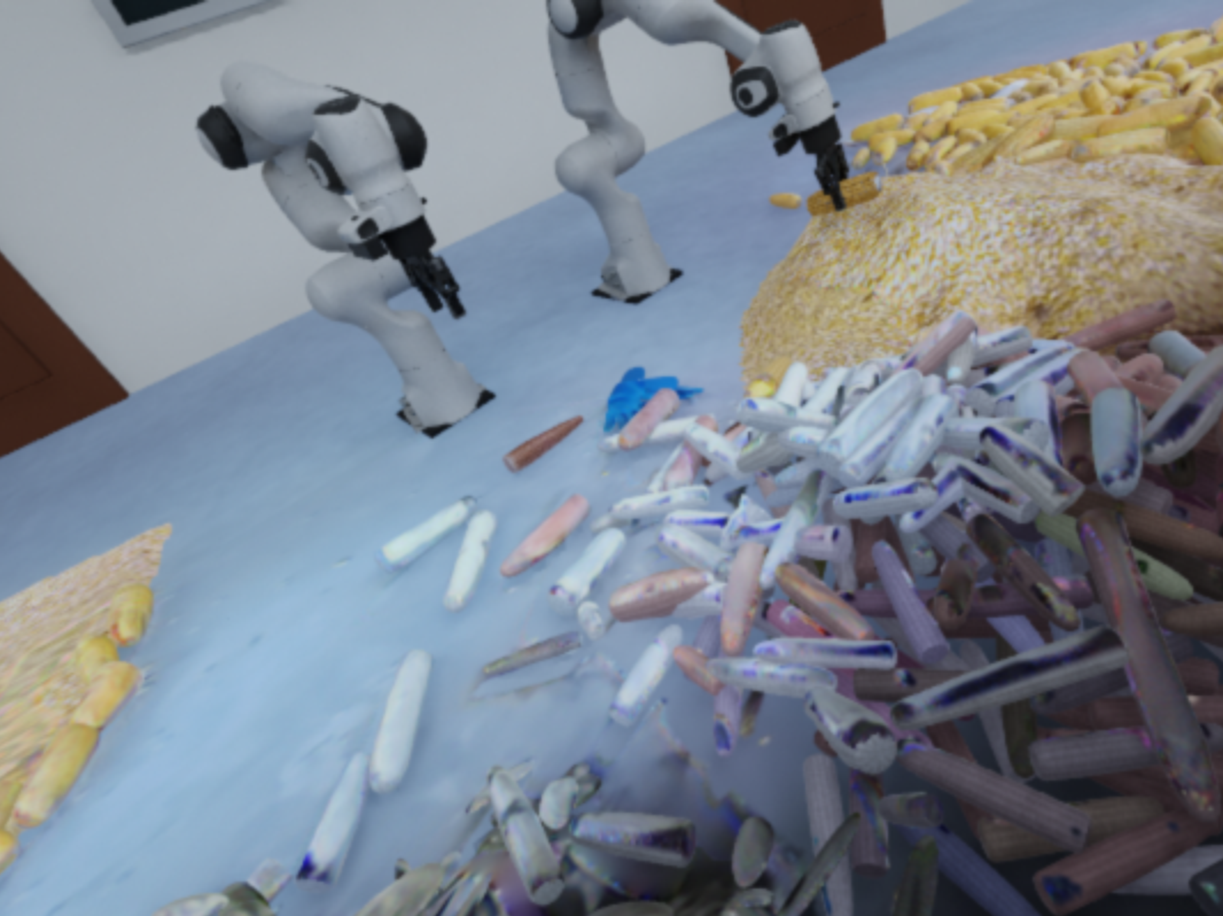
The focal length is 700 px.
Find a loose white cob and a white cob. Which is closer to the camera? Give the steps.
Loose white cob: pixel (478, 552), depth: about 109.3 cm
White cob: pixel (595, 556), depth: about 98.0 cm
Depths: 98.0 < 109.3
Answer: white cob
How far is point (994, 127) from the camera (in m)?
1.88
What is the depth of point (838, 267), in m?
1.38
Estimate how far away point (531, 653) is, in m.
0.90
